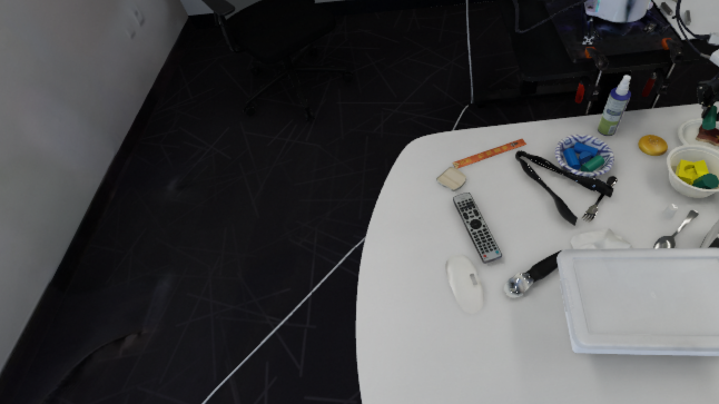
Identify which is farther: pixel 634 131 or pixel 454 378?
pixel 634 131

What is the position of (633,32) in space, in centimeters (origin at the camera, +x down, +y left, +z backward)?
(-49.2, -80.1, -118.6)

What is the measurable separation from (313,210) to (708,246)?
1.618m

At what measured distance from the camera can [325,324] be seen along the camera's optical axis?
1.801 metres

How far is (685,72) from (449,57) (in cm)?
134.9

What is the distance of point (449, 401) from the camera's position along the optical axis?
33.83 inches

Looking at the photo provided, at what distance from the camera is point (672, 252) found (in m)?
0.826

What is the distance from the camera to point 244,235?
2.144m

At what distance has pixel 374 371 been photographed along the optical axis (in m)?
0.921

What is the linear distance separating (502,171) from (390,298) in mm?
475

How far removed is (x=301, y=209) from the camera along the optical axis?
217.7 centimetres

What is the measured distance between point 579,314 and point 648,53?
0.819 metres

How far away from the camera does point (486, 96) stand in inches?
91.68

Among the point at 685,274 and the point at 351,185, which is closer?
the point at 685,274

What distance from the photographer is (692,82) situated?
87.97 inches

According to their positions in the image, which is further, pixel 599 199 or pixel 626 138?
pixel 626 138

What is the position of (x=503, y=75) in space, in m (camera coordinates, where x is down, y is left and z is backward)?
(-0.762, -0.874, -2.524)
